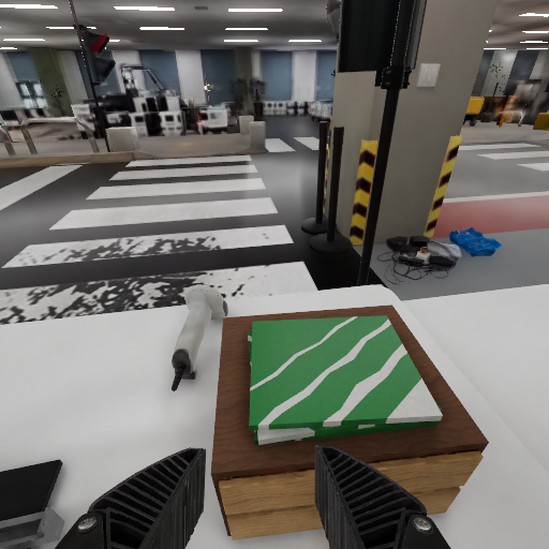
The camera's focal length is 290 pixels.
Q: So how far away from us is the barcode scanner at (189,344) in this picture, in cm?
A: 42.3 centimetres
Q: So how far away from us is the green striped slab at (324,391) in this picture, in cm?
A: 24.8 centimetres
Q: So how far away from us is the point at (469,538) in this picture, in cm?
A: 27.6 centimetres
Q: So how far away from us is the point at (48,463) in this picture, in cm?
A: 32.9 centimetres
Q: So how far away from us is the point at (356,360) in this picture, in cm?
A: 27.6 centimetres
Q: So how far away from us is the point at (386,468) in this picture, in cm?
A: 22.6 centimetres
